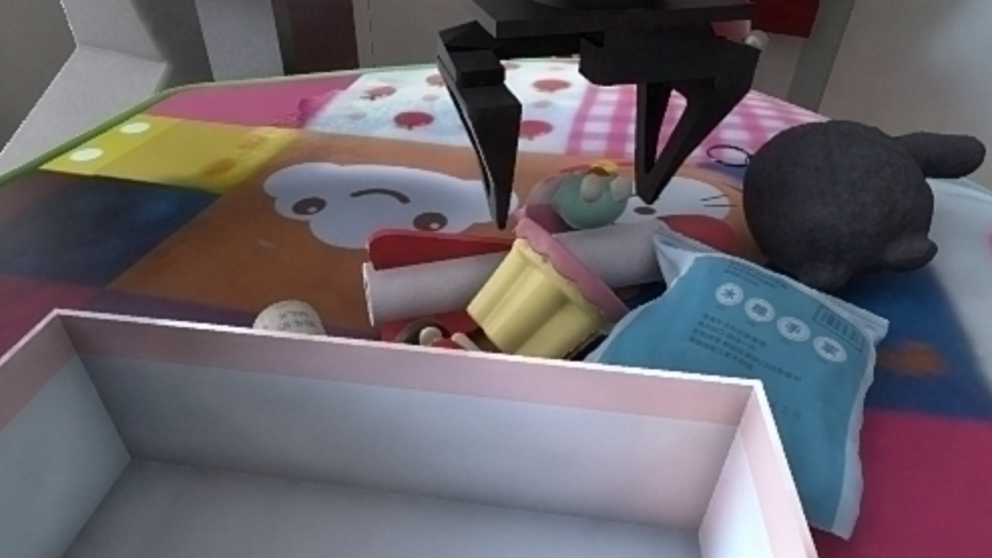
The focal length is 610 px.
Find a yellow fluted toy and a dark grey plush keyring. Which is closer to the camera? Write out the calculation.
Yellow fluted toy: pixel (541, 324), depth ≈ 21.7 cm
Dark grey plush keyring: pixel (836, 189), depth ≈ 25.4 cm
Comparison: 21.7 < 25.4
Answer: yellow fluted toy
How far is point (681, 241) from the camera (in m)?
0.27
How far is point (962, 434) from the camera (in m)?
0.22
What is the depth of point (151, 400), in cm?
18.6
